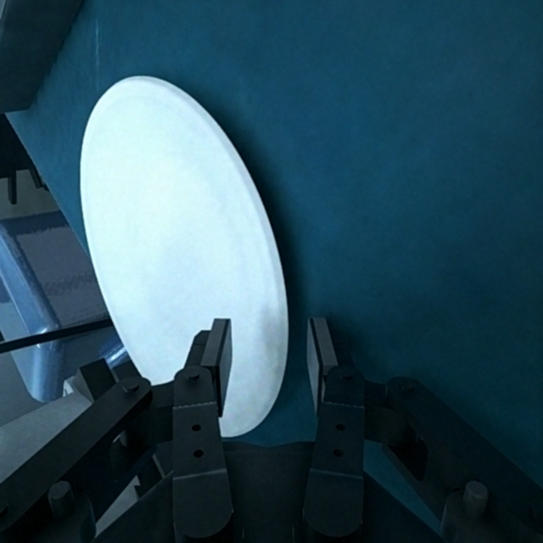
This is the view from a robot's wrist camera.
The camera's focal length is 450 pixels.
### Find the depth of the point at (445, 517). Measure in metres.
0.110 metres or so.

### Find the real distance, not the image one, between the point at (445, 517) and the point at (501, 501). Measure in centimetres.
Roughly 1.5 centimetres in a straight line.

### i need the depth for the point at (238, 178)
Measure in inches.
It's 7.3 inches away.

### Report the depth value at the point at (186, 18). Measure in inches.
I'd say 8.4 inches.

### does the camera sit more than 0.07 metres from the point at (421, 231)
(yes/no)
yes

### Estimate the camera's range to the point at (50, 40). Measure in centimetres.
The point at (50, 40) sits about 30.9 centimetres away.

